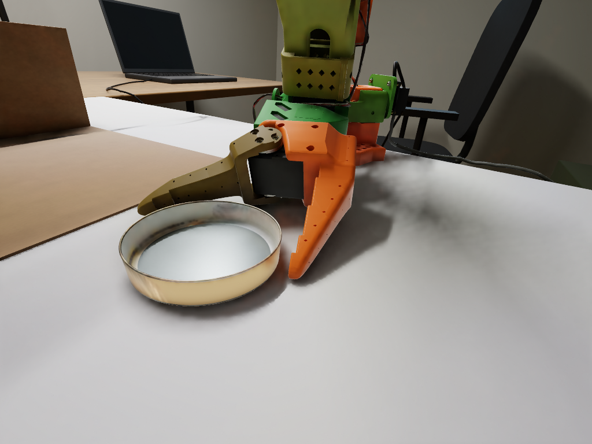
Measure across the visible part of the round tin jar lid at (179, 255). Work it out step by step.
Actual span ≈ 7.5 cm
Opposite edges: (123, 263), (280, 243)
Span in the image = √((280 − 123)² + (263 − 243)²) = 158 px
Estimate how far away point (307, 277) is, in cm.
14.4
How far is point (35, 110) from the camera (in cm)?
32.2
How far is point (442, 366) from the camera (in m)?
0.105
